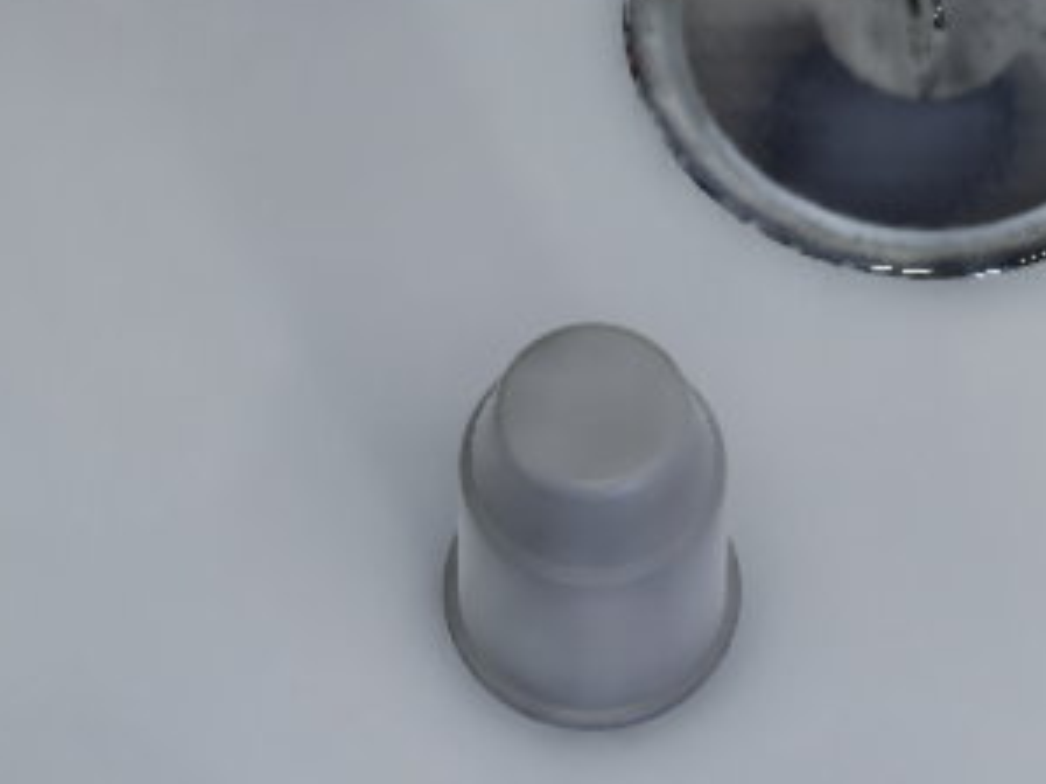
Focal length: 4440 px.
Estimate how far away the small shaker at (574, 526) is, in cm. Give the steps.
Real size ≈ 4.0 cm
Edges: (458, 526), (727, 526)
Size in pixels = 727 − 458 = 269 px
Depth = focal length × real size / size in pixels = 4440 × 4.0 / 269 = 66.0 cm
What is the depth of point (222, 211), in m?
0.728
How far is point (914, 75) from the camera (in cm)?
73.3
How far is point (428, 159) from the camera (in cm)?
73.2
